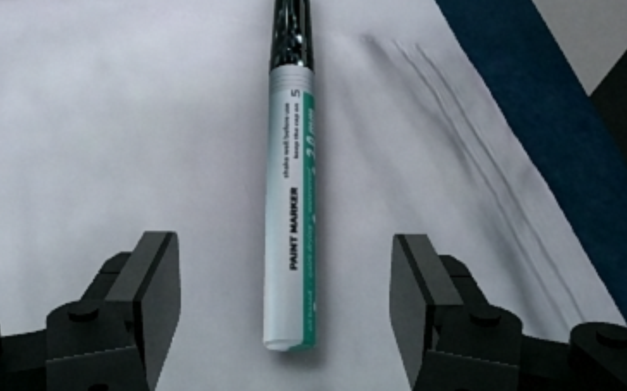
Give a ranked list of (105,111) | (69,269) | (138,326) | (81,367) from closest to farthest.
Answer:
(81,367) < (138,326) < (69,269) < (105,111)

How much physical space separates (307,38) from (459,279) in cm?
13.5

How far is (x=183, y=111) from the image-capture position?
0.826 feet

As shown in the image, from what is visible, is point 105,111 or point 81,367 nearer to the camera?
point 81,367

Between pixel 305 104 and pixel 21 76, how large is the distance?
108mm

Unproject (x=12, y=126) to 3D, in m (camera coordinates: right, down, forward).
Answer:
(-0.109, -0.025, 0.247)

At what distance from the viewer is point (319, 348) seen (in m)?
0.223

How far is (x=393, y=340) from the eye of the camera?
22.5 cm

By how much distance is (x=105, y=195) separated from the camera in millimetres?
240

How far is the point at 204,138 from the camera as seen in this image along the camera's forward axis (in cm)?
24.9

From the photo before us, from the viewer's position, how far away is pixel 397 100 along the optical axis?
255 mm

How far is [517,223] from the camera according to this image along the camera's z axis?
0.244 m

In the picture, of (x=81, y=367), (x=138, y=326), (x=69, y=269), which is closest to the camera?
(x=81, y=367)

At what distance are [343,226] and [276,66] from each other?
6.1cm

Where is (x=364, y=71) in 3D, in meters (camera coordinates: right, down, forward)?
(0.019, -0.046, 0.260)

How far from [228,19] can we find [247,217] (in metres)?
0.082

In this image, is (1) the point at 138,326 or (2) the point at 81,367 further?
(1) the point at 138,326

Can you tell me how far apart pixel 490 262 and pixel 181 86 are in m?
0.125

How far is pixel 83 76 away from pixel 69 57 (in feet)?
0.035

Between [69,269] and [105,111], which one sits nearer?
[69,269]

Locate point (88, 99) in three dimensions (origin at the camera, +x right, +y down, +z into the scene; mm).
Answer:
(-82, -35, 252)

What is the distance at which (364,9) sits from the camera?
27.4 centimetres

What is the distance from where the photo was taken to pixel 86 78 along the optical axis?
255mm
